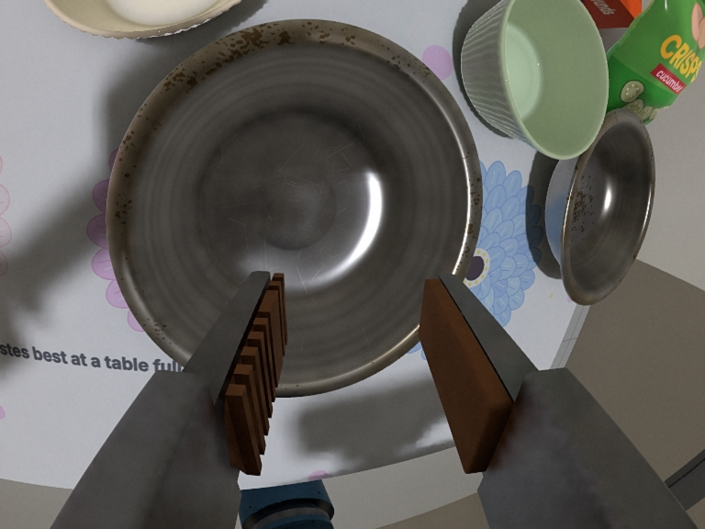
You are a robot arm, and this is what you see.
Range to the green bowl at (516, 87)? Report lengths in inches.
Around 9.0in.
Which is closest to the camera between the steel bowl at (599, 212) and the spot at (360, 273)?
The spot at (360, 273), by the look of it.
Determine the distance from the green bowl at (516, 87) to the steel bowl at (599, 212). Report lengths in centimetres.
The distance is about 19.4cm.
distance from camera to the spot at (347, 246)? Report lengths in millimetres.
Approximately 222mm.
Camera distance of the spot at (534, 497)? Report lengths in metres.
The spot at (534, 497) sits about 0.029m away.
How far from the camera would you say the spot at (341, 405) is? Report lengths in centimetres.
About 28.2cm from the camera.
